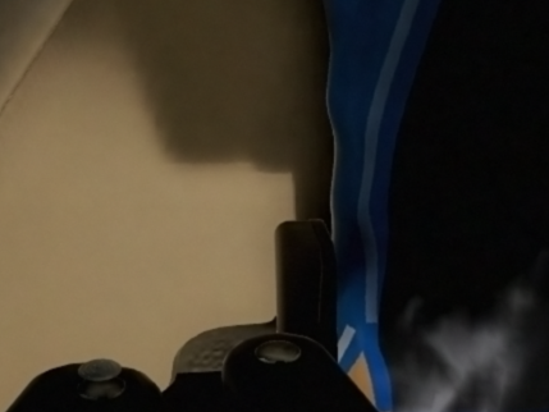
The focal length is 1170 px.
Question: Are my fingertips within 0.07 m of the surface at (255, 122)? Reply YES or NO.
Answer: YES

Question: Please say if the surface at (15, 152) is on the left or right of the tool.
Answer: left

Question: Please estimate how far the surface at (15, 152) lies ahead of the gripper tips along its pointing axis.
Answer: 0.018 m

